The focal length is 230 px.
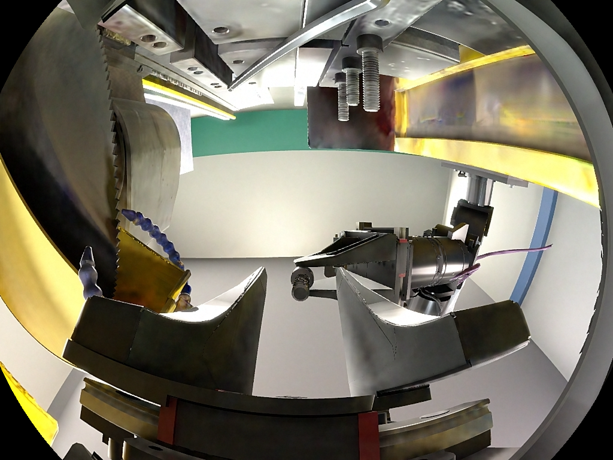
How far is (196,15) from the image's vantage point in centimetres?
6.6

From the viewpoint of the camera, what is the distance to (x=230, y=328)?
0.253ft

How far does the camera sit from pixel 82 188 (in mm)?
129

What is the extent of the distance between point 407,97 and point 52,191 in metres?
0.65

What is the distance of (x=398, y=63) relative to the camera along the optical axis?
0.17 metres

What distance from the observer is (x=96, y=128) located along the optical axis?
11.4 centimetres

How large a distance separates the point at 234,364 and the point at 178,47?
172 millimetres

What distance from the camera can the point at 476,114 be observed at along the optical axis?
24.8 centimetres

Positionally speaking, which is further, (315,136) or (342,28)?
(315,136)

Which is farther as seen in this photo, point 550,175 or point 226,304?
point 550,175

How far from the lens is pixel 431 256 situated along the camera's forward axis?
0.680ft

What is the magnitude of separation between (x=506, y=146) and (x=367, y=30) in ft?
0.75

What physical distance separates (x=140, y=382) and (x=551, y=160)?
30.2 centimetres

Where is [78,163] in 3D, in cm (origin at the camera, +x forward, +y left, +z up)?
(12.0, 19.2, 5.6)

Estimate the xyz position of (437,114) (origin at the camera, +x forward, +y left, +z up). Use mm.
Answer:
(348, -247, 218)

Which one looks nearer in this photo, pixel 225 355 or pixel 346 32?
pixel 225 355

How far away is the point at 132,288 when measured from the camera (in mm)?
229

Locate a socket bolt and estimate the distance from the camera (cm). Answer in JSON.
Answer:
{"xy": [303, 280], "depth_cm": 13.2}
